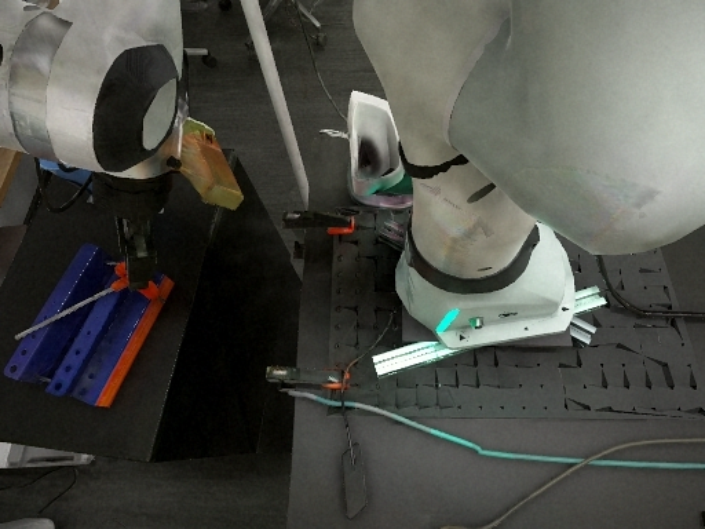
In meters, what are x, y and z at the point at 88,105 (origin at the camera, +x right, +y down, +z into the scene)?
(-0.159, -0.096, 0.259)

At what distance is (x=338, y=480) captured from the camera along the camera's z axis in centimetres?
51.4

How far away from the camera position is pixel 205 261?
671mm

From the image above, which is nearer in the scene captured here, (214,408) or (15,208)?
(214,408)

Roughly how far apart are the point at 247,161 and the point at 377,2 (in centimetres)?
177.8

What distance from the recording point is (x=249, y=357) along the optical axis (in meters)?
0.90

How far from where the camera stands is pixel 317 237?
2.136ft

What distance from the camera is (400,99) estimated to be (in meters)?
0.28

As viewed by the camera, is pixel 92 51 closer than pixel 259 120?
Yes

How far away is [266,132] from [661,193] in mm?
1977

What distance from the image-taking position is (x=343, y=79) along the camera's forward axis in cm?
208.9

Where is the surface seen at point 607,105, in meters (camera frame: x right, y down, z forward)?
(0.104, -0.065, 0.175)

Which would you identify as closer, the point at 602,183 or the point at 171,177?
the point at 602,183

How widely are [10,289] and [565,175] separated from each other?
0.80 metres

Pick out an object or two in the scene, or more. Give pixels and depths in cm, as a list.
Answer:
- chair (322, 39): 213.4 cm

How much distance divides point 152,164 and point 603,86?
0.37 m

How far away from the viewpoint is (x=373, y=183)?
0.49 m

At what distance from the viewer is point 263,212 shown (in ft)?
3.04
